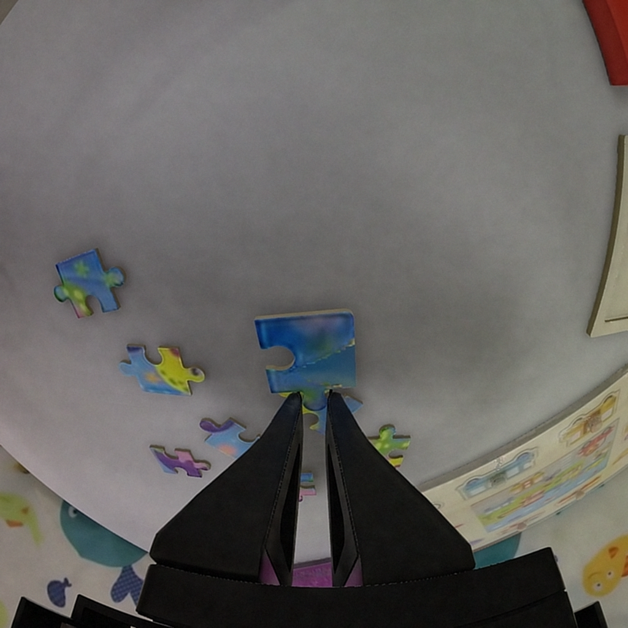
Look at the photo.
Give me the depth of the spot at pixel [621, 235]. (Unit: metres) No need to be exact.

0.10

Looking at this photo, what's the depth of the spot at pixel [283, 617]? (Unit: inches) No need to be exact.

1

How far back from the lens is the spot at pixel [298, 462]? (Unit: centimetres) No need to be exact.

9

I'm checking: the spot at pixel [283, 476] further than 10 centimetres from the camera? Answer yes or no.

No.

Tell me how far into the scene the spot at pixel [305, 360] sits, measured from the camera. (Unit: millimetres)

100

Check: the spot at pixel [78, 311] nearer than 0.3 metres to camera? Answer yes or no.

Yes.

